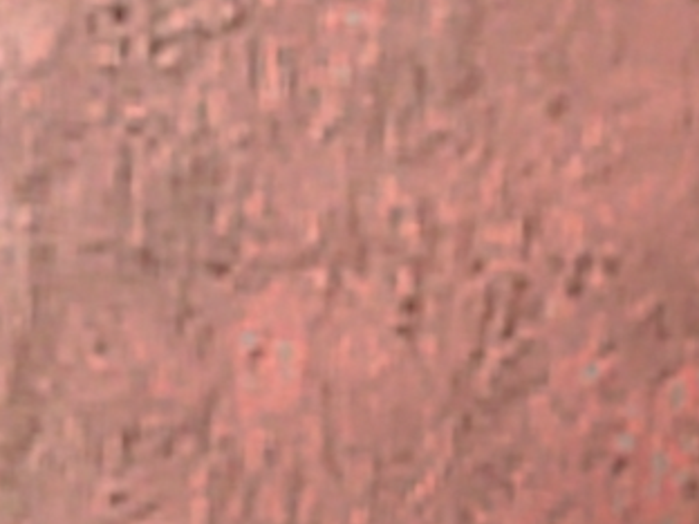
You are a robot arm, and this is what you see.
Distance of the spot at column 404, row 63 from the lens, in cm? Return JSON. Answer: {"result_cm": 15.0}
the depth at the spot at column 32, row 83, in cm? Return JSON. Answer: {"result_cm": 14.6}
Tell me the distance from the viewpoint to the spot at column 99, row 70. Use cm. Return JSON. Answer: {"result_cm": 14.7}
